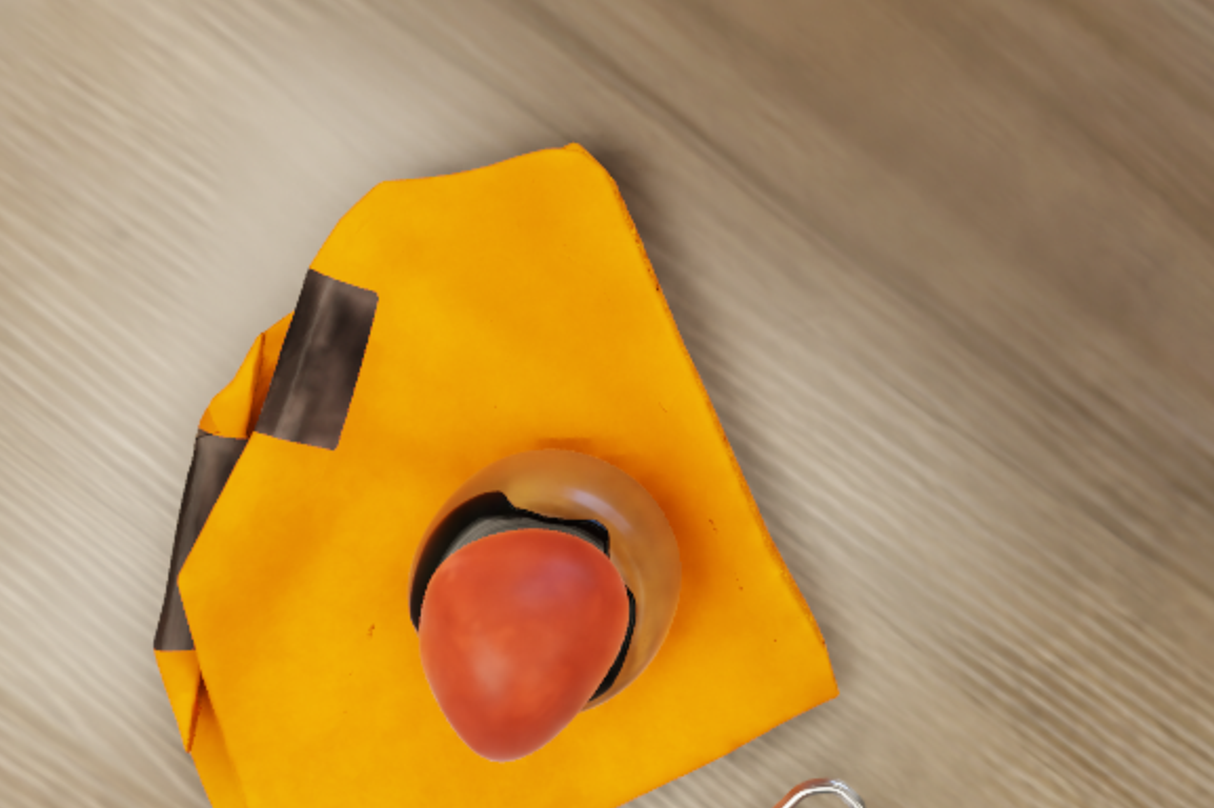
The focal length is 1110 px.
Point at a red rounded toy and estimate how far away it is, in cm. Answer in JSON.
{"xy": [508, 634], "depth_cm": 21.0}
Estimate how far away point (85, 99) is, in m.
0.277
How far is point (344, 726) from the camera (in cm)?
27.3
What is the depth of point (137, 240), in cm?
27.9
